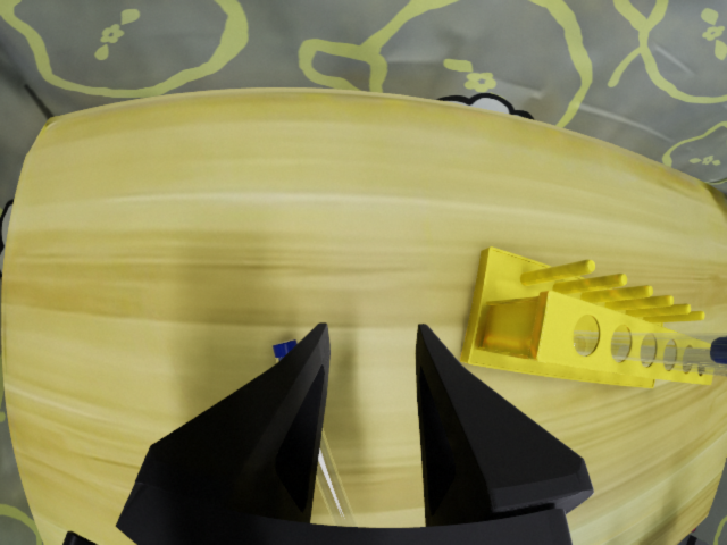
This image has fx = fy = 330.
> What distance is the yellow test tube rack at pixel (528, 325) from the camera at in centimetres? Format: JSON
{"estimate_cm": 16.2}
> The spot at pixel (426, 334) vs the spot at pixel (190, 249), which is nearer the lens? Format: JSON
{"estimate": "spot at pixel (426, 334)"}
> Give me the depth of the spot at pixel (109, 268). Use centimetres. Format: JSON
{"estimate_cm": 19.5}
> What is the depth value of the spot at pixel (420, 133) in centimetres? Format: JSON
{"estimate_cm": 23.7}
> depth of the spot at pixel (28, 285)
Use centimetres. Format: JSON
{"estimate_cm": 18.1}
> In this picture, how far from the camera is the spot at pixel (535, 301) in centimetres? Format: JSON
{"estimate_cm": 15.9}
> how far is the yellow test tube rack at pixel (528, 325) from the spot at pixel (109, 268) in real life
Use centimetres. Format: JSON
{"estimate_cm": 28.2}
